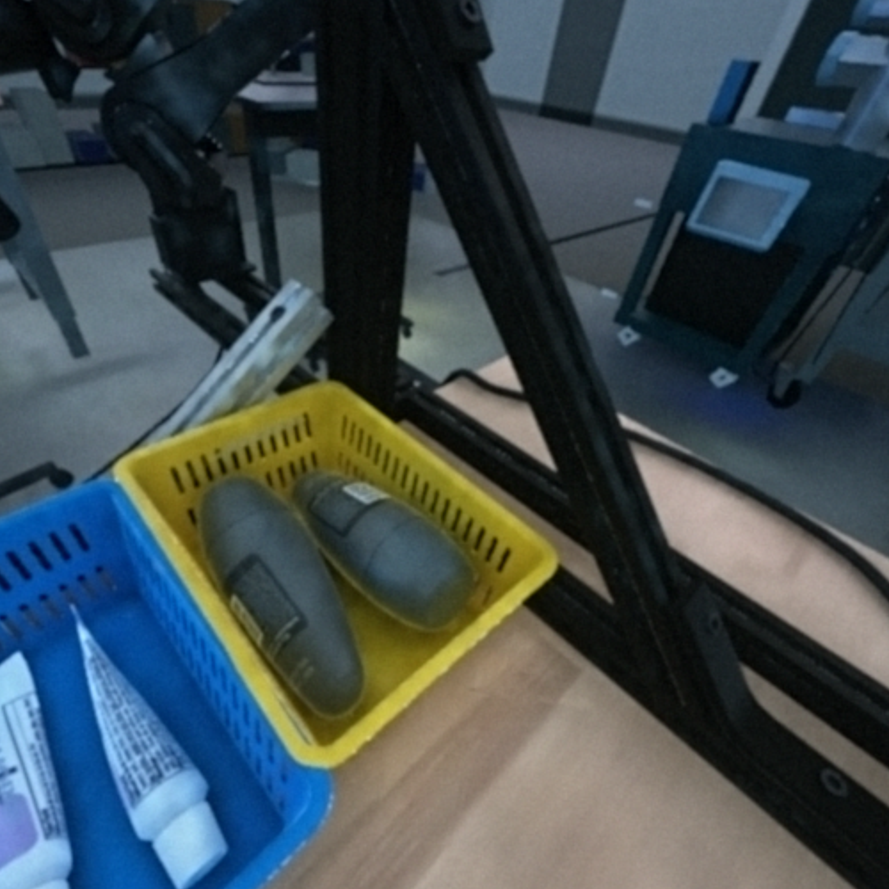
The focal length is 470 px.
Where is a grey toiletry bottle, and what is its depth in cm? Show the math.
Pixel: (404, 559)
Edges: (348, 579), (412, 508)
Span in the image = √((412 - 348)² + (579 - 508)²) = 96 px
Real span ≈ 4.2 cm
Distance from the camera = focal length × real span / span in the image = 470 × 4.2 / 96 = 20.6 cm
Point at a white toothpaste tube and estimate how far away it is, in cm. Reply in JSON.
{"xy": [13, 783], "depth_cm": 15.1}
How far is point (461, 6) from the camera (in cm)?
13.7
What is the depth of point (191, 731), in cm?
17.8
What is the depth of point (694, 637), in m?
0.165
